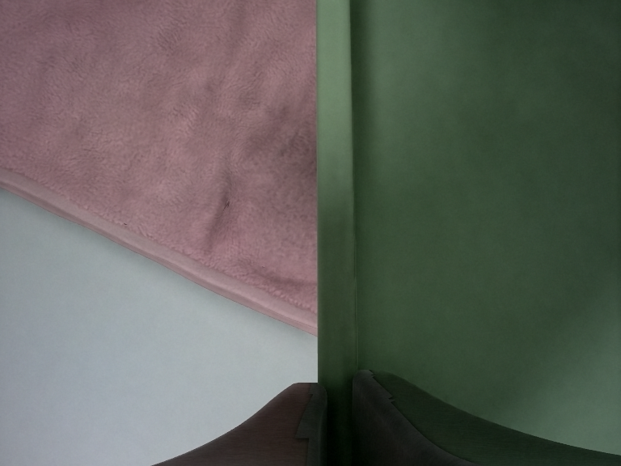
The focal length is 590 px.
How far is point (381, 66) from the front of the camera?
0.381 feet

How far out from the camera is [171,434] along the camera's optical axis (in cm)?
25.8

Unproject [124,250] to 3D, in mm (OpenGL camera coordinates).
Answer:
(-86, -8, -274)

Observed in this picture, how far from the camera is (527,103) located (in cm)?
13.9

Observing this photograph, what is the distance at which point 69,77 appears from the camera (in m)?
0.28

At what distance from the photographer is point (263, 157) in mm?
269

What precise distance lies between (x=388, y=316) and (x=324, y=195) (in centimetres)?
2.8

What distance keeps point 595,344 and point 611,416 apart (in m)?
0.02

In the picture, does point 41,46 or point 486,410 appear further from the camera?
point 41,46

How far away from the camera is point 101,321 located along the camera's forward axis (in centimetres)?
26.8

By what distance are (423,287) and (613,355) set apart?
0.06 meters

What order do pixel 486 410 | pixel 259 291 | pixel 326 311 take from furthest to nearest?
pixel 259 291 → pixel 486 410 → pixel 326 311

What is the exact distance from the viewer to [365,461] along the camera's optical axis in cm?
7.0

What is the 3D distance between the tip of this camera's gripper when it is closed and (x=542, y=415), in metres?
0.05

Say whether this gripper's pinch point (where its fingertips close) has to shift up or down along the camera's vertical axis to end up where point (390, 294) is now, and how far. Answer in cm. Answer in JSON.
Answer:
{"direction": "up", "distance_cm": 2.0}

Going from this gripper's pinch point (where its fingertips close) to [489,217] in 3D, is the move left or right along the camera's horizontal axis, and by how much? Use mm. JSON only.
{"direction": "right", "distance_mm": 33}

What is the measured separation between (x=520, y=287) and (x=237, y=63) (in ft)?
0.64

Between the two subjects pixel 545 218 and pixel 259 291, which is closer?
pixel 545 218

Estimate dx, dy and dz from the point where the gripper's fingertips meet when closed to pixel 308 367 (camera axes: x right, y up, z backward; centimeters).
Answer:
(-0.5, -2.9, -17.4)

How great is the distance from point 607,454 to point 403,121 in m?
0.08

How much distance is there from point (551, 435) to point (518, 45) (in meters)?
0.09

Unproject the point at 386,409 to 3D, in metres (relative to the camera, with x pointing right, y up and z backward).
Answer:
(0.008, -0.018, -0.061)

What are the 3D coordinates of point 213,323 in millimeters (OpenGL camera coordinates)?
(-44, -41, -268)

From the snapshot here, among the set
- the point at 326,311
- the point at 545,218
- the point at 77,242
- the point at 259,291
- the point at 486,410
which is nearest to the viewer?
the point at 326,311

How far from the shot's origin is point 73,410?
0.853 feet

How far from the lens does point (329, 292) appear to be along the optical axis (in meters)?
0.09
